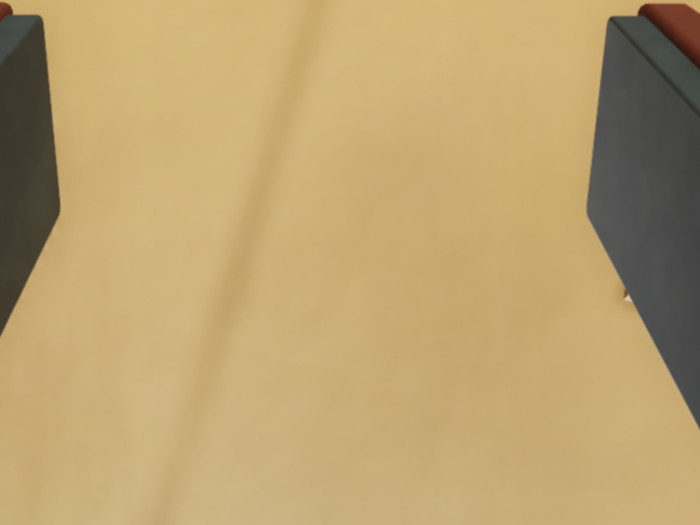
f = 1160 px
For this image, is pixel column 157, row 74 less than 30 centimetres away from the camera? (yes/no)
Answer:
Yes
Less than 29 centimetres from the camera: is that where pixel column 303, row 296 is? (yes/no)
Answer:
Yes
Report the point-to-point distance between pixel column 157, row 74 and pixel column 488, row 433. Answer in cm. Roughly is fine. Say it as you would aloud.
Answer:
Seven centimetres
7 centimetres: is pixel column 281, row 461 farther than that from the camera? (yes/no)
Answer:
Yes
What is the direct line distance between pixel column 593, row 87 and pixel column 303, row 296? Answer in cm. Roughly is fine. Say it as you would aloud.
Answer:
Five centimetres
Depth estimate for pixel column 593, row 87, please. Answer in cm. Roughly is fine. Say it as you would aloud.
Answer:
Fifteen centimetres
